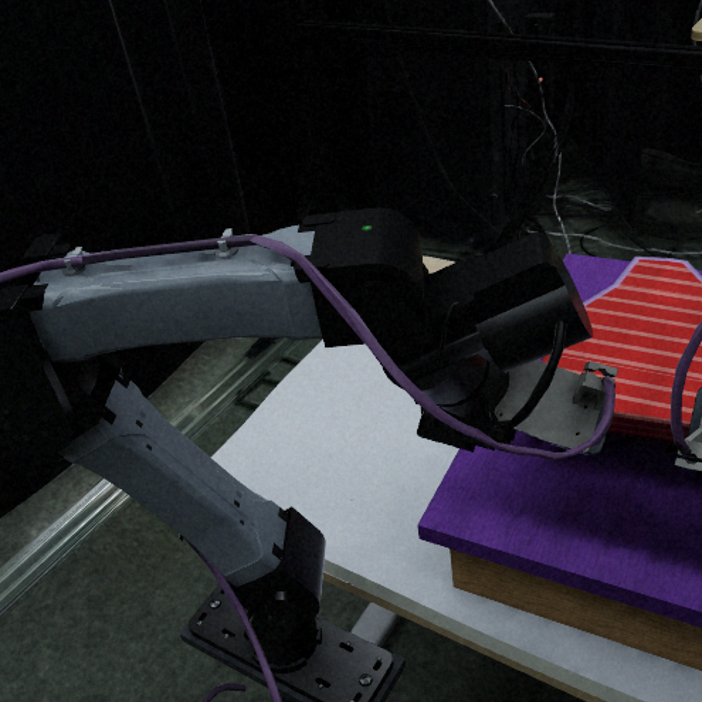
nearer to lens (the point at (254, 516) / the point at (234, 182))	point at (254, 516)
nearer to lens (the point at (88, 565) / the point at (484, 400))	point at (484, 400)
nearer to lens (the point at (671, 48) / the point at (455, 498))	point at (455, 498)
